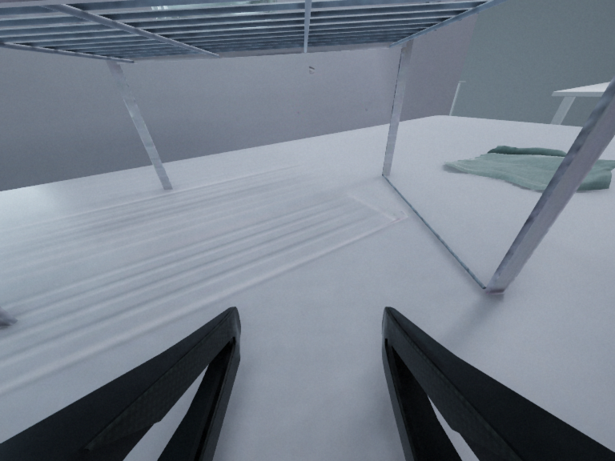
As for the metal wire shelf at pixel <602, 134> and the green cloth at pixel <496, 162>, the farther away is the green cloth.
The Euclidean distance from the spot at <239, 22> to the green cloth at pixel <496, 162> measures 39.3 cm.
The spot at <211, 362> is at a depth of 8.3 cm.
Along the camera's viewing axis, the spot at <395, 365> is 8.0 cm out.
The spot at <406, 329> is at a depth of 7.3 cm.
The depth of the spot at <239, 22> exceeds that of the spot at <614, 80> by 4.8 cm.
